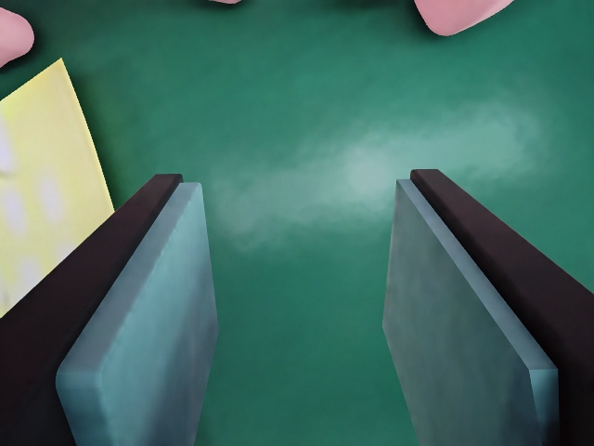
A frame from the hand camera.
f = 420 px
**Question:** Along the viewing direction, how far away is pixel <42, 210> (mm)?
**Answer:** Somewhere near 148 millimetres.

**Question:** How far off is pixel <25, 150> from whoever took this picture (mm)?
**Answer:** Approximately 146 millimetres.

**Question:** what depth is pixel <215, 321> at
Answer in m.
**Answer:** The depth is 0.07 metres.

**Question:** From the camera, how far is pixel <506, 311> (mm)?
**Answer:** 34 millimetres or so.

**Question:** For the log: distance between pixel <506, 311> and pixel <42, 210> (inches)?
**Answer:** Just about 6 inches.

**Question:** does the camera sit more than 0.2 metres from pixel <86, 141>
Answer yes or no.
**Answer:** No.

